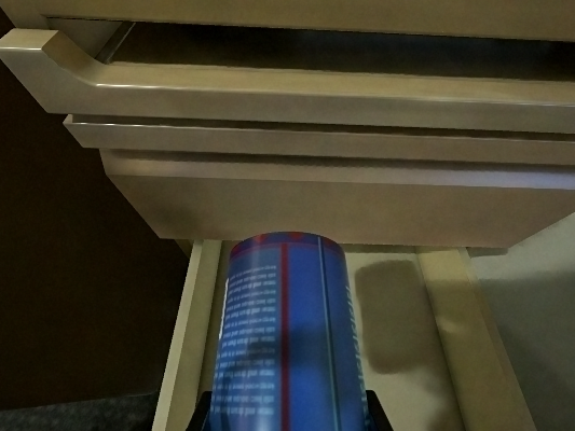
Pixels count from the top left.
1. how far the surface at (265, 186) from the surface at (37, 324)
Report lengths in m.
They're about 0.271m apart.
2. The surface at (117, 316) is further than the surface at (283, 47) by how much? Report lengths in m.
Around 0.211m deeper.
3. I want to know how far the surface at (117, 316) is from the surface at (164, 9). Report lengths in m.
0.404m or so.
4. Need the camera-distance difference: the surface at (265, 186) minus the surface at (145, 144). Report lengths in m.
The surface at (265, 186) is farther by 0.035m.
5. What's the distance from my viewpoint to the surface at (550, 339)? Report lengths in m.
0.322m or so.
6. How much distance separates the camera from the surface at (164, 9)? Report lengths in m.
0.119m, roughly.
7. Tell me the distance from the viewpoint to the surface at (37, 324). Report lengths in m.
I'd say 0.254m.
